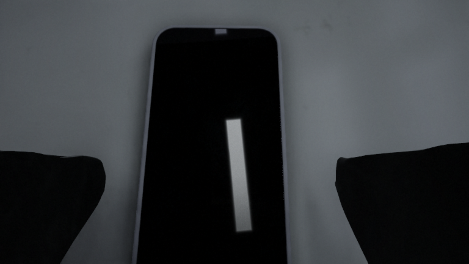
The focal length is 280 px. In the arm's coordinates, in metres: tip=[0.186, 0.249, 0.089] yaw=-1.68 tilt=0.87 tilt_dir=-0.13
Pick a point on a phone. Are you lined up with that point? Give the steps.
Phone: at (213, 99)
Spot straight below the gripper: (220, 170)
Gap right in the image ≈ -0.004 m
Gap up in the image ≈ 0.038 m
Image right, in the arm's axes = (cos(yaw), sin(yaw)) = (cos(-1.68), sin(-1.68)) = (-0.109, -0.994)
Image up, in the arm's axes = (-sin(yaw), cos(yaw)) = (0.994, -0.109)
Move = gap right × image right + gap up × image up = -0.004 × (-0.109, -0.994) + 0.038 × (0.994, -0.109) = (0.038, 0.000) m
New position = tip + move = (0.186, 0.249) + (0.038, 0.000) = (0.224, 0.249) m
Length of the move = √(0.038² + 0.000²) = 0.038 m
Lined up (within 0.02 m)? 0.038 ≥ 0.02, so no
